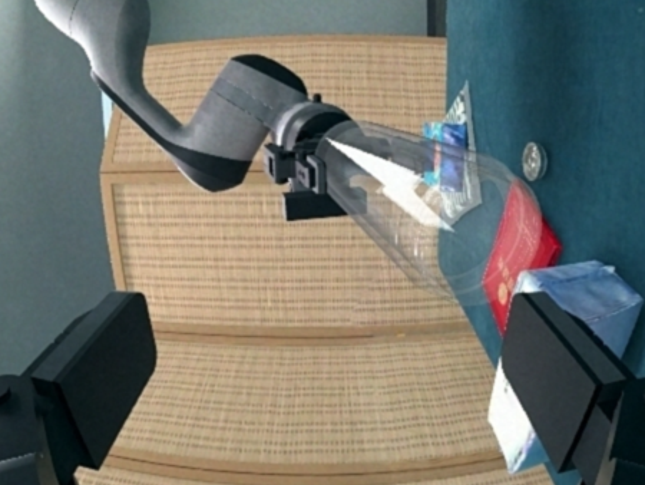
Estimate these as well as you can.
Estimate depth: the striped cloth package at pixel (453,116).

83.1 cm

What depth would a depth sensor at the camera report for the small metal strainer at pixel (535,167)?

51.2 cm

Which one is less deep in the scene, the spot at (258,141) or the spot at (295,274)?

the spot at (258,141)

Depth estimate for the clear cylindrical container at pixel (482,205), please.

21.1 cm

How much more depth does the spot at (353,347) have than the spot at (568,114)?

81.6 cm

What's the straight distance from the spot at (221,313) over to the small metal strainer at pixel (535,167)?

101.5 cm

Identify the one closer to the camera: the spot at (221,313) or the spot at (301,408).

the spot at (301,408)

What distance is the spot at (331,438) from the camera at?

92.5 cm

